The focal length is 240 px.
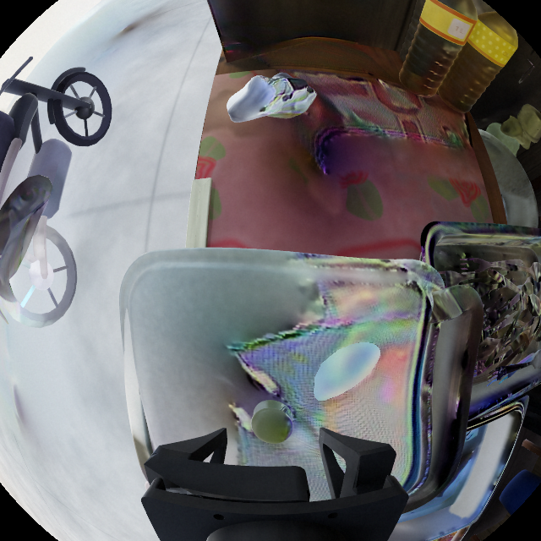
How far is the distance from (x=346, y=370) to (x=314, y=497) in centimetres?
14.8

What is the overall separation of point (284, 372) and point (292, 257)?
9.3 cm

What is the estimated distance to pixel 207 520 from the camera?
49 millimetres

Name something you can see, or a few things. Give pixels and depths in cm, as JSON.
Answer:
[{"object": "brown liquid bottle", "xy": [422, 73], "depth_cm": 25.9}, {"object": "white crumpled plastic bag", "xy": [258, 103], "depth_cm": 26.8}]

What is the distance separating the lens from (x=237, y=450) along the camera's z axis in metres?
0.17

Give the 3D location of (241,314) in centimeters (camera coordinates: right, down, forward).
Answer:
(-2.3, 3.4, 18.1)

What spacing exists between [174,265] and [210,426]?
143mm

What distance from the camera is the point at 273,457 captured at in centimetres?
16.6

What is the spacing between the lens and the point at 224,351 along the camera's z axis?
0.586ft

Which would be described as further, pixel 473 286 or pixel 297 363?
pixel 473 286

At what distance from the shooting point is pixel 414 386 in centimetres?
17.1

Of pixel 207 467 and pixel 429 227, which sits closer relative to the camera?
pixel 207 467

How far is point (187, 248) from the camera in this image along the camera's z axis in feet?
0.62

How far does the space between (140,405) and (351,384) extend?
193mm

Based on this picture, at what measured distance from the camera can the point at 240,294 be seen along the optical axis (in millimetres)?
181

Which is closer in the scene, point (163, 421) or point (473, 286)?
point (163, 421)

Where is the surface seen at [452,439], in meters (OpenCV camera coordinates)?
(0.199, 0.185, 0.156)

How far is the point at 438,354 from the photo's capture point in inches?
8.42
